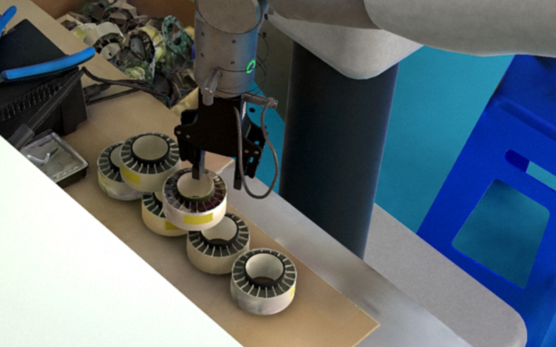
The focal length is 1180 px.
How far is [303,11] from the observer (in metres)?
0.934

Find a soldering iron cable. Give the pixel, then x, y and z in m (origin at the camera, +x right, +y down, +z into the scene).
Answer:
(120, 82), at (-0.182, -0.106, 1.369)

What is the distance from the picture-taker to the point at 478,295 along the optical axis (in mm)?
1893

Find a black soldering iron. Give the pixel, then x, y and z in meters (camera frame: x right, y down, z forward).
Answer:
[26, 132], at (-0.271, -0.045, 1.276)

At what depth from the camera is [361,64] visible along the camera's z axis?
129.4cm

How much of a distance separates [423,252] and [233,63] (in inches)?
37.95

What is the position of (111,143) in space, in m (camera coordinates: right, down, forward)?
(-0.194, -0.036, 1.379)

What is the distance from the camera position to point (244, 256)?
1.235 metres

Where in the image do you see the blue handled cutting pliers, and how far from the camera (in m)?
[64, 64], 1.326 m

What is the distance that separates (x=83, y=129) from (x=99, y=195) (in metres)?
0.109

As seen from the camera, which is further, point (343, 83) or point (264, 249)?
point (343, 83)

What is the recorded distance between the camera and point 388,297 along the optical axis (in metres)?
1.250

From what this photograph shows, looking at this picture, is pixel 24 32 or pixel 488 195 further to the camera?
pixel 488 195

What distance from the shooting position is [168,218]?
124.5 centimetres

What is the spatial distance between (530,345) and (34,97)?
42.85 inches

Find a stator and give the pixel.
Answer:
[253, 289]

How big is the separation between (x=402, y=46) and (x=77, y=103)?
38.0 cm

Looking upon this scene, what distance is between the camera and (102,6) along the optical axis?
7.293ft

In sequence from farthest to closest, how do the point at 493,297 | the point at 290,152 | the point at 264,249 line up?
the point at 493,297 > the point at 290,152 > the point at 264,249

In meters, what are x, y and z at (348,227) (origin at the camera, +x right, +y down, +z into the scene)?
(0.093, 0.071, 1.556)

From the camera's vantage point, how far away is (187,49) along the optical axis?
2106 millimetres
